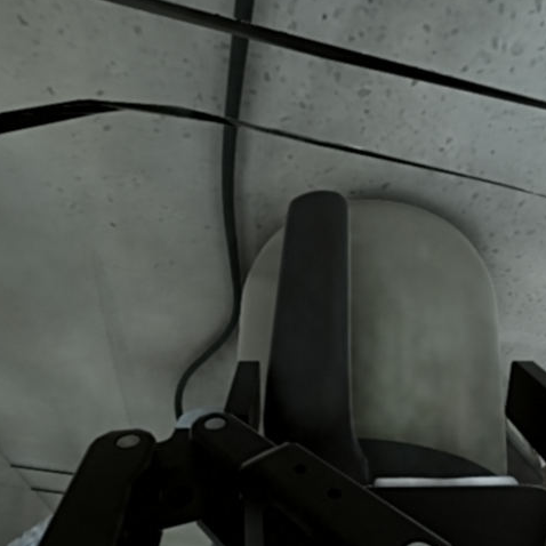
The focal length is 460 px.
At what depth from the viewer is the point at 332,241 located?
169 mm

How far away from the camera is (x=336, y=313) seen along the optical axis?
14.9 cm

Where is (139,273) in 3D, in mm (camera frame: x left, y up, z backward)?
(89, -2, -328)

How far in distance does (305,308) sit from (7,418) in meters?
0.51

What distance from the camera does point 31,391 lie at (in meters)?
0.48

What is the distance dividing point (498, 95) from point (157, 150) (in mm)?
225

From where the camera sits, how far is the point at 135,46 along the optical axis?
0.720ft

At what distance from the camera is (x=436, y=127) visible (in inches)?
8.69

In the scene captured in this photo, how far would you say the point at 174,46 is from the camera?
216mm

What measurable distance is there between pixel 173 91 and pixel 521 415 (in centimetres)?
20.6

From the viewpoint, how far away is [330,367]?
0.448 feet

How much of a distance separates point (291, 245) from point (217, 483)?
0.09 metres

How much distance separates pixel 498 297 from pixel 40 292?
1.084 feet

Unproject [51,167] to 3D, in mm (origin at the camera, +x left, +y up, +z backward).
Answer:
(122, 58, -275)

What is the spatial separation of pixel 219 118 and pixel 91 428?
52.8 cm

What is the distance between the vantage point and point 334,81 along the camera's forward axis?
0.21 m

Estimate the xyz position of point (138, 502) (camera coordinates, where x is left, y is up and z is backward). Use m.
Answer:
(0.028, -0.051, -0.101)

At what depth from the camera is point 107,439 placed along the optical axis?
0.10 m
